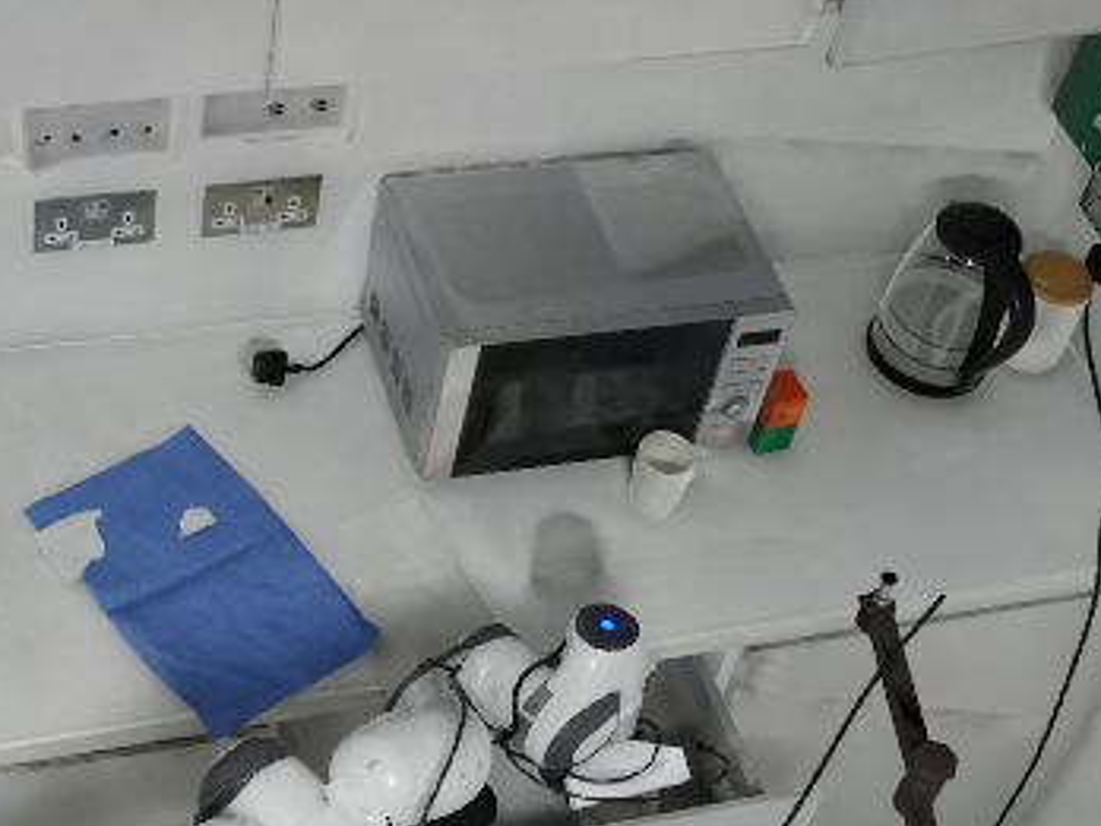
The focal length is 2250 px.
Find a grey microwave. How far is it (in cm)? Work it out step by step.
Position in the image: (504, 305)
Endpoints: (367, 334), (783, 288)
Size in pixels = sqrt((783 - 367)^2 + (334 - 288)^2) = 419 px
Physical size: about 51.5 cm
Distance from the camera = focal length * physical size / size in pixels = 2250 * 51.5 / 419 = 276.6 cm
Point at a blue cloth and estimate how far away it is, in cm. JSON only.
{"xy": [270, 631], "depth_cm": 257.3}
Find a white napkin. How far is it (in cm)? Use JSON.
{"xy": [450, 599], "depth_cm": 264.1}
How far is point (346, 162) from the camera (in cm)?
272.3
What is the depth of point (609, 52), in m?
2.298
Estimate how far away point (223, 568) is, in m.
2.623
